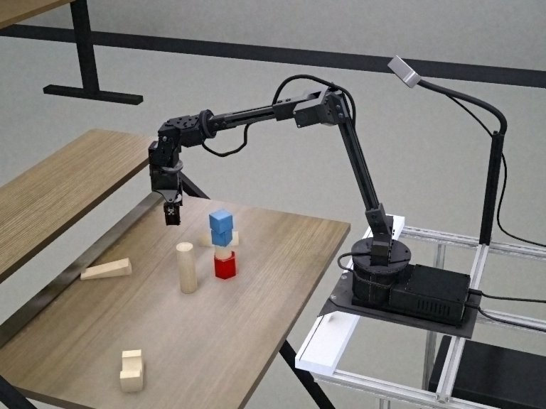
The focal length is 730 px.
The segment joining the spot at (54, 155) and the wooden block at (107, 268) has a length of 0.30 metres.
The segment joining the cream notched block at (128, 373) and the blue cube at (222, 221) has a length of 0.32 metres.
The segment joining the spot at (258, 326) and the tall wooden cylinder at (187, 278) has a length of 0.16 metres.
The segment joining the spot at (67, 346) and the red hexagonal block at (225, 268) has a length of 0.30 metres.
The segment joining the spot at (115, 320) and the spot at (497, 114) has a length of 0.76 metres.
